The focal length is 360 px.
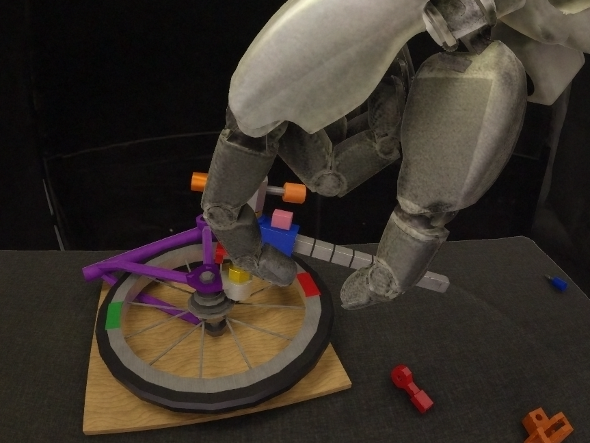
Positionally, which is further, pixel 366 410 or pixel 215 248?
pixel 215 248

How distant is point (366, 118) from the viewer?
15.7cm

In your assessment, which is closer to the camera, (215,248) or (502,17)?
(502,17)

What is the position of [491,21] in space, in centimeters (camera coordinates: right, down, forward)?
(6.0, -6.1, 8.5)

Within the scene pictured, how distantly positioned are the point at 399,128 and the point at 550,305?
20.01 inches

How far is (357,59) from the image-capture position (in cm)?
9.4

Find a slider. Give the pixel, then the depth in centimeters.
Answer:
(543, 428), 24.9 centimeters

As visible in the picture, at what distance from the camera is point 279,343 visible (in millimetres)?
393

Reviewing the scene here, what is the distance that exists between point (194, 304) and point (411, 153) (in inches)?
12.67

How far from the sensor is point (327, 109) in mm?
107

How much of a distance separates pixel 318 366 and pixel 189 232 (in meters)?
0.275

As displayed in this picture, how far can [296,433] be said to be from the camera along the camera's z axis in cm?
30.1

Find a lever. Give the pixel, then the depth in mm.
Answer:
[399, 379], 343 mm

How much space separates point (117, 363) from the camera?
0.982ft

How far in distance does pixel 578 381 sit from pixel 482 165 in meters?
0.435

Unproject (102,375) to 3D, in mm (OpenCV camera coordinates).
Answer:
(-216, 170, 331)

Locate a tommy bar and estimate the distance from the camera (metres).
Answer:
[295,195], 0.334 metres

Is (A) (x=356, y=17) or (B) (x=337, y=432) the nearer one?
(A) (x=356, y=17)

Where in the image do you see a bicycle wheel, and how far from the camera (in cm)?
[140, 361], 30.3 cm

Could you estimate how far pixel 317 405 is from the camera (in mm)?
329

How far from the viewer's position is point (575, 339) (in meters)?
0.380
